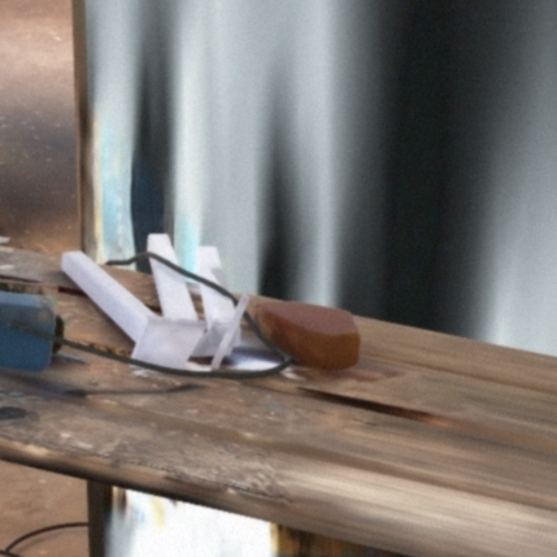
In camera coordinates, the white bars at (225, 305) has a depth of 14.0 ft.
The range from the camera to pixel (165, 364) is 13.5 ft.
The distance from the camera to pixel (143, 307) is 13.9 ft.
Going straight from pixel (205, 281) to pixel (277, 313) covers 0.5 ft.
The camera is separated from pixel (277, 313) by 13.9 ft.
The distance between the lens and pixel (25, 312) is 13.3 ft.
